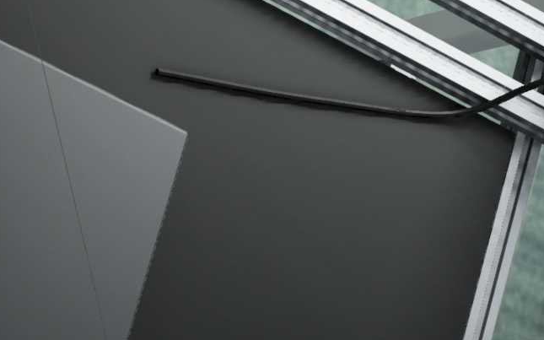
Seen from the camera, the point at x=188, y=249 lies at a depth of 260 cm.
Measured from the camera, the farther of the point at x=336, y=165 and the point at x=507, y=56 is the point at x=507, y=56.
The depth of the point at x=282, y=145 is 267 cm.
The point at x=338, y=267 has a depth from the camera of 269 cm.
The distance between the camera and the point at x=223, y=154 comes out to 263 cm.
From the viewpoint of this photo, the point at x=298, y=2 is 267 cm away.
